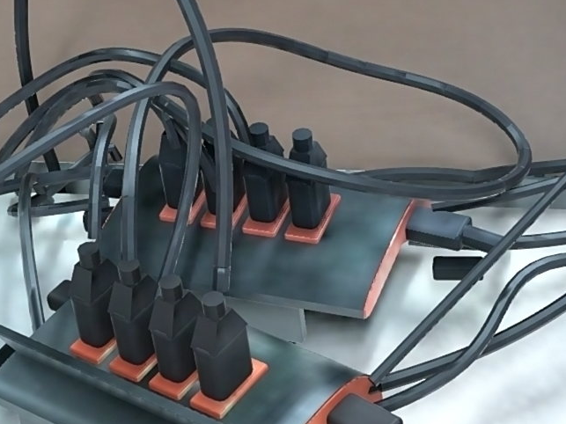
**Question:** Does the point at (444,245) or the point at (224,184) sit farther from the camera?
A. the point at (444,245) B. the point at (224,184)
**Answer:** A

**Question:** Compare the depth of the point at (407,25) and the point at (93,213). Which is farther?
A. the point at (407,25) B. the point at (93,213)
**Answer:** A

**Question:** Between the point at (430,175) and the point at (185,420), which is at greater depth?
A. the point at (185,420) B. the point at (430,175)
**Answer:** B

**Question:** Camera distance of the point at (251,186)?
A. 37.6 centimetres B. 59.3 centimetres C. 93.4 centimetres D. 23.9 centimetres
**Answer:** B

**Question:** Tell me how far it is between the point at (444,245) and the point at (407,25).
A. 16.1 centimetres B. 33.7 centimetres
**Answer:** A

